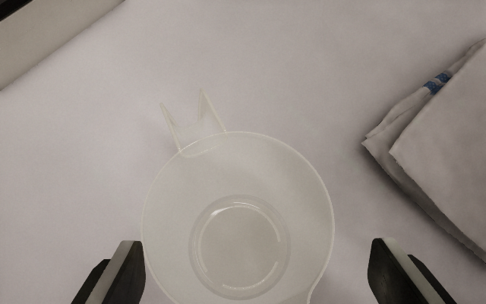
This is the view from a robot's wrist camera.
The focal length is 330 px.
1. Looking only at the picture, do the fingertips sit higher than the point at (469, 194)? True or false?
False
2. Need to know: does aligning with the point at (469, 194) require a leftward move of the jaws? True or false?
False
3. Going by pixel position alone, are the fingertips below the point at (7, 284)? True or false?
False
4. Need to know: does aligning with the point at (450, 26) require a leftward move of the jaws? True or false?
False
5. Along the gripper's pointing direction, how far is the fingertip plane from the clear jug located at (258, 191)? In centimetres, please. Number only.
7.6
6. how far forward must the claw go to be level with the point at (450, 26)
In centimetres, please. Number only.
20.1
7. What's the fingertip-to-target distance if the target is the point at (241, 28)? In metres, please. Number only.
0.216
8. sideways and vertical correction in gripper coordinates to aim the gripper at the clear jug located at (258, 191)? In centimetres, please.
right 0.5, down 1.8
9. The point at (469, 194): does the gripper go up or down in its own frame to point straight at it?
down
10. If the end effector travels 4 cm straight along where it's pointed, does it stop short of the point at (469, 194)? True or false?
True
